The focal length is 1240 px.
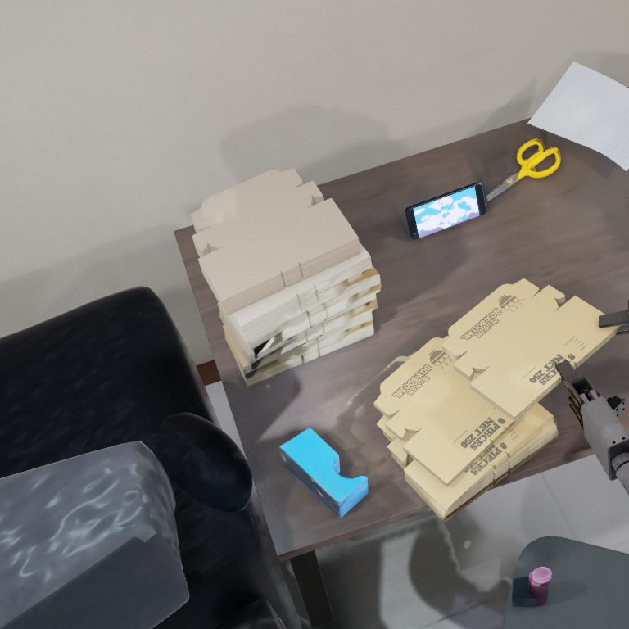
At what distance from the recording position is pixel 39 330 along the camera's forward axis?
2342 millimetres

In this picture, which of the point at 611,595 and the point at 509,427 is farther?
the point at 611,595

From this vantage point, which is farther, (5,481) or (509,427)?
(509,427)

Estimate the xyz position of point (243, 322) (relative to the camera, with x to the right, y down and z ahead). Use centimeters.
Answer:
(-12.1, 1.3, 210.8)

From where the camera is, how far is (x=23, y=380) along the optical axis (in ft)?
7.428

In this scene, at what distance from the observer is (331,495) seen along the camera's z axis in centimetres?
210.8

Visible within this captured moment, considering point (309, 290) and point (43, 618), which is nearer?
point (43, 618)

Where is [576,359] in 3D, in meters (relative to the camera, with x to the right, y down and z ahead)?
(0.443, 0.075, 2.087)

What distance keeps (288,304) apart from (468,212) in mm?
527

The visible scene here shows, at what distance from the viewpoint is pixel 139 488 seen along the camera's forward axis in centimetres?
186.0

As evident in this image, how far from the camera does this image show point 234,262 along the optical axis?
6.972ft

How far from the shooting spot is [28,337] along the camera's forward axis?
2335 millimetres

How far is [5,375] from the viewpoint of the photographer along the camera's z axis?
7.477 feet

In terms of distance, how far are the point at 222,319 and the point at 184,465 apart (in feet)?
1.153

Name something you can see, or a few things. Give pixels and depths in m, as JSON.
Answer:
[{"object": "yellow scissors", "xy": [492, 194], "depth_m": 2.508}, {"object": "white paper", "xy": [576, 118], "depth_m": 2.552}, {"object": "small dark box", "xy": [521, 587], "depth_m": 2.339}]

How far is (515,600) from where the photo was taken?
2.334 m

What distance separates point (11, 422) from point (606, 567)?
3.799ft

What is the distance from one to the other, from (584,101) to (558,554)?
924 millimetres
